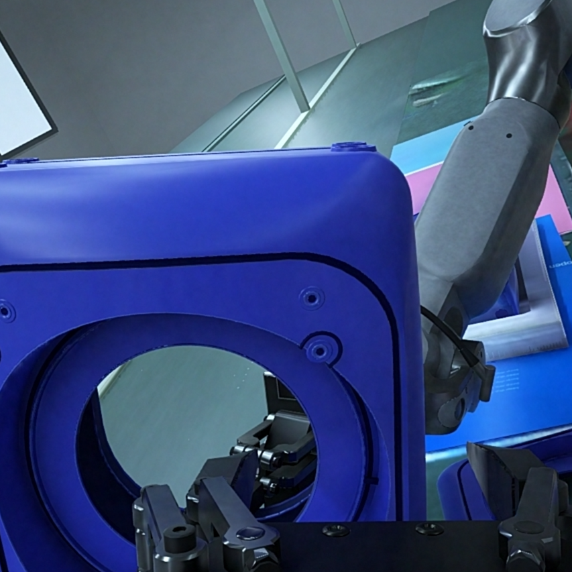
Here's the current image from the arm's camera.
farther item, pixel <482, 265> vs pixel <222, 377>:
pixel <222, 377>
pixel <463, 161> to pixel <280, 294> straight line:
38 cm
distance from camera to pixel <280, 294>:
20 cm
